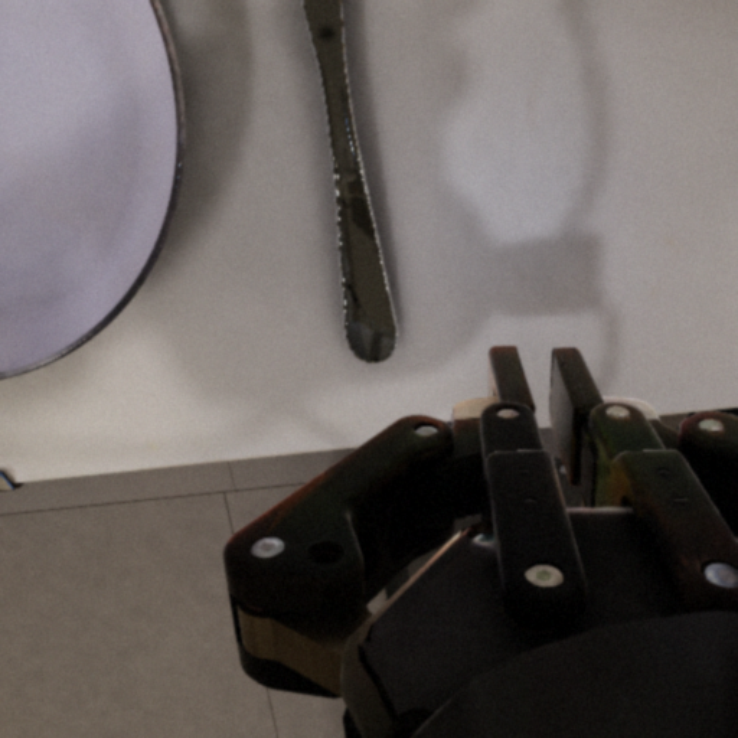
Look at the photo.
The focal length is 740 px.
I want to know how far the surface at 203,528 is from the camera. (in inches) 37.2
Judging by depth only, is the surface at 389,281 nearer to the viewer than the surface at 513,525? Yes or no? No.
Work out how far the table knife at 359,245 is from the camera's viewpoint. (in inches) 10.4
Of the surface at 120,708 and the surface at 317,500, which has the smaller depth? surface at 317,500
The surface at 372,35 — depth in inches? 9.9
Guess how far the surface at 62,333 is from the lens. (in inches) 10.2
